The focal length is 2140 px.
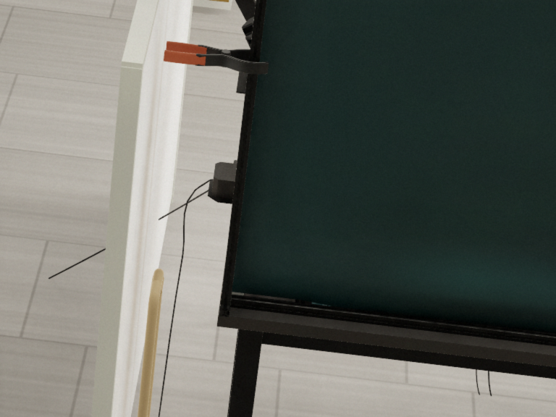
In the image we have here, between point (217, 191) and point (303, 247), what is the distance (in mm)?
429

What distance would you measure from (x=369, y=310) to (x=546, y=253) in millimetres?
384

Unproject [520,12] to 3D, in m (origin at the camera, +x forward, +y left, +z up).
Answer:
(4.005, -0.453, 0.367)

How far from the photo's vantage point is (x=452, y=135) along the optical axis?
4.137m

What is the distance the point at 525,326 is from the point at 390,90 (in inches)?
24.15

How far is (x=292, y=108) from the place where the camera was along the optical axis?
4.124 metres

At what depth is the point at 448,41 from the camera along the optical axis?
404.1cm

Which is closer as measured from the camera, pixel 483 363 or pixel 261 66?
pixel 261 66

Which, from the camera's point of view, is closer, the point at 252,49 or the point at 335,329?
the point at 252,49

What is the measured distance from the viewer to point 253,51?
4046mm

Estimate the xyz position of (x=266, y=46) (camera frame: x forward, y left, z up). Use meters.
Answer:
(4.063, 0.021, 0.307)

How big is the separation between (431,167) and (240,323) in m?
0.514

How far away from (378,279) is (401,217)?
0.152 metres

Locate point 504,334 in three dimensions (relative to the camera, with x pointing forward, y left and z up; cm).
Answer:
(435.7, -46.1, -25.6)

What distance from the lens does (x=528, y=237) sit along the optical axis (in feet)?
13.909

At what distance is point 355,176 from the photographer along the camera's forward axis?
419.1cm

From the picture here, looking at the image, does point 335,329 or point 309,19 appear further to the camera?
point 335,329

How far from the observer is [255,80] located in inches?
160.44

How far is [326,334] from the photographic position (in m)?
4.337

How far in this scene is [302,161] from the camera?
4.180 metres

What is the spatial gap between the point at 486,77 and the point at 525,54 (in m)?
0.088
